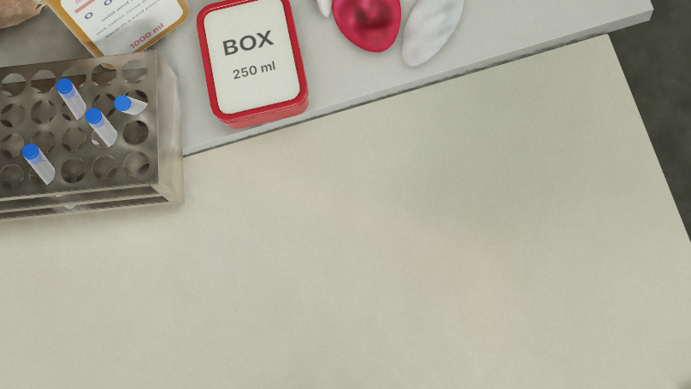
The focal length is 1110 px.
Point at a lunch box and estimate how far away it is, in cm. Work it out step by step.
Location: (262, 85)
Endpoints: (204, 69), (300, 49)
Apparent span = sqrt((300 - 204)^2 + (69 - 49)^2) = 98 px
True span ≈ 8.4 cm
Depth = focal length * true span / apparent span = 1110 * 8.4 / 98 = 95.1 cm
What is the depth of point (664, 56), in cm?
173.0
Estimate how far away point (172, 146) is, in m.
0.928
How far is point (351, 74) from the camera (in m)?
0.971
